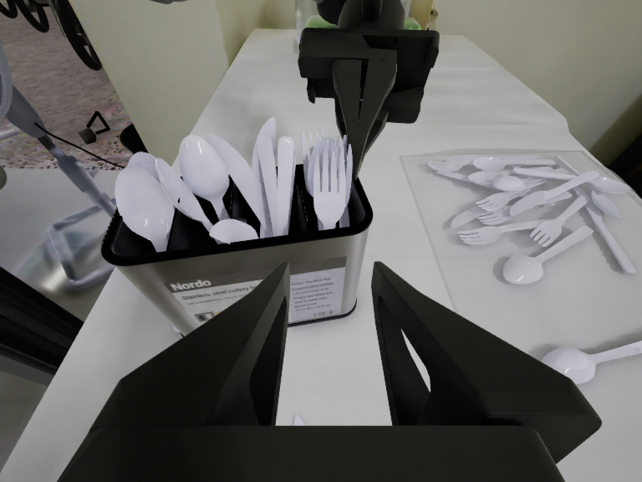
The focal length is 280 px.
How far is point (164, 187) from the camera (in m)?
0.19
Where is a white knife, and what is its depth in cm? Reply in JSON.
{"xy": [232, 159], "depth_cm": 21.8}
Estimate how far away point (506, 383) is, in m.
0.05
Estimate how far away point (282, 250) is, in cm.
18.9
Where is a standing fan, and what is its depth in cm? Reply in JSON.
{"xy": [76, 255], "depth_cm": 121.1}
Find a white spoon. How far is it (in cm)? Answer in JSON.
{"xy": [195, 210], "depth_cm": 22.2}
